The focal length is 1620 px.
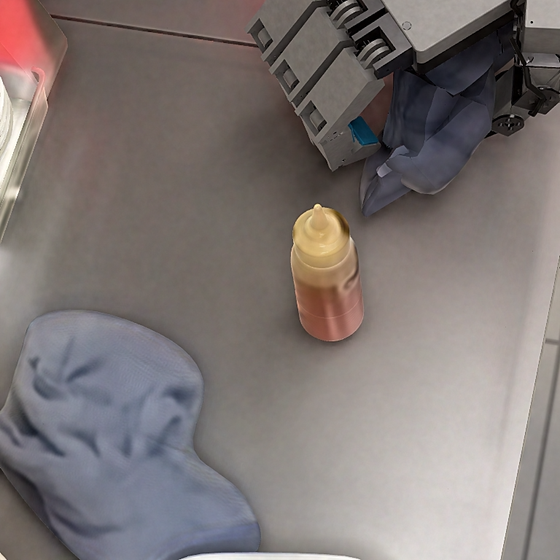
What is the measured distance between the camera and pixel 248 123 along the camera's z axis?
1.139 m

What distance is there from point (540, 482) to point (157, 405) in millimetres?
916

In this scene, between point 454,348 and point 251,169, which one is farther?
point 251,169

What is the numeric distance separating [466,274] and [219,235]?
0.551 ft

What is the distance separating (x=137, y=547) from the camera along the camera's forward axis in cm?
97.2

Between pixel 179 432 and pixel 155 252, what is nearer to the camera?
pixel 179 432

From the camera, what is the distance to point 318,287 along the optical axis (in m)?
0.984

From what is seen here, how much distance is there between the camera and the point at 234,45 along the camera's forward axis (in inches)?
46.16

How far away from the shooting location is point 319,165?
1117 millimetres

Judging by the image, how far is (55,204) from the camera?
112.1cm

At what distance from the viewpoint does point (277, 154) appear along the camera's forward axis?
3.689 feet

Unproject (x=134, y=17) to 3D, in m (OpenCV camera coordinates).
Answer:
(-0.107, -0.193, 1.193)

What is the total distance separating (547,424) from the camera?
6.117 ft

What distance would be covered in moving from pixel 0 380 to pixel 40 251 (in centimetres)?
9.7

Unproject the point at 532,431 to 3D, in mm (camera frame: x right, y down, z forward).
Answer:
(290, 174, 1862)

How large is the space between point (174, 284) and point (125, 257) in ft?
0.133

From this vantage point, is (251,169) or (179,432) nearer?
(179,432)
